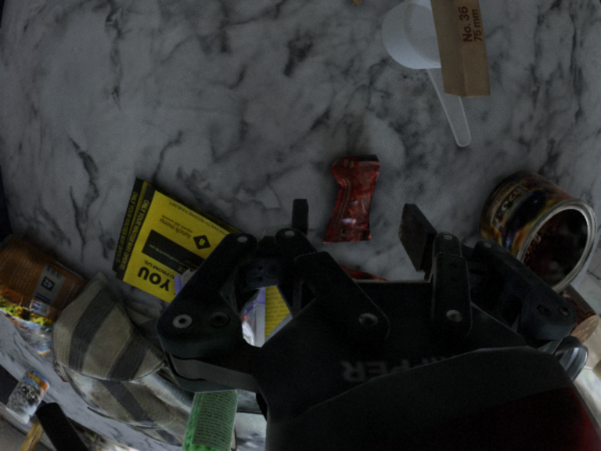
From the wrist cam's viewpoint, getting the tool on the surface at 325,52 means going up.
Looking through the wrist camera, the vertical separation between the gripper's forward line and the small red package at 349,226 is 2.9 centimetres down.
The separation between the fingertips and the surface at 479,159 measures 11.9 centimetres.
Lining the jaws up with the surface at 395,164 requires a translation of 3.8 centimetres right and 1.6 centimetres up.
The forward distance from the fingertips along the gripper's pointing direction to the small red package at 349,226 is 3.9 centimetres.
